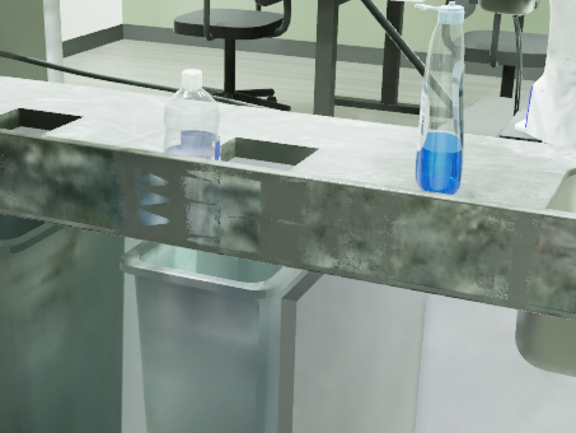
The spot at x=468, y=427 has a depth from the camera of 1.76 metres.
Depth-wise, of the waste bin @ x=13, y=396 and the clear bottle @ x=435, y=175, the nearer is the clear bottle.
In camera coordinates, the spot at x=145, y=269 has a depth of 1.39 metres.
